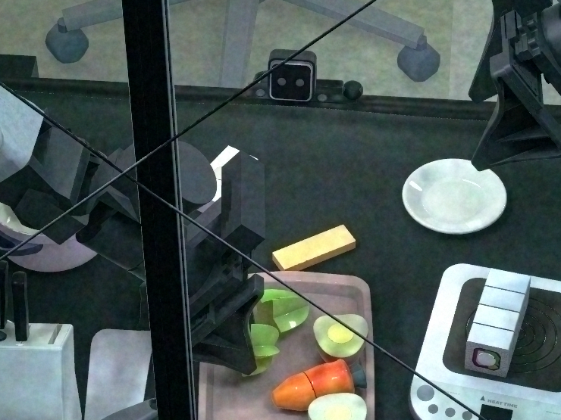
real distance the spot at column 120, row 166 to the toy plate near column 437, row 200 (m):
0.4
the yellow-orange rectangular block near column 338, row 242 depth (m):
1.9
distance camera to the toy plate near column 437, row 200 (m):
1.9
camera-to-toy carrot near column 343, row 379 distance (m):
1.7
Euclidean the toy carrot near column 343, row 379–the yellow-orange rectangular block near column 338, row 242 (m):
0.2
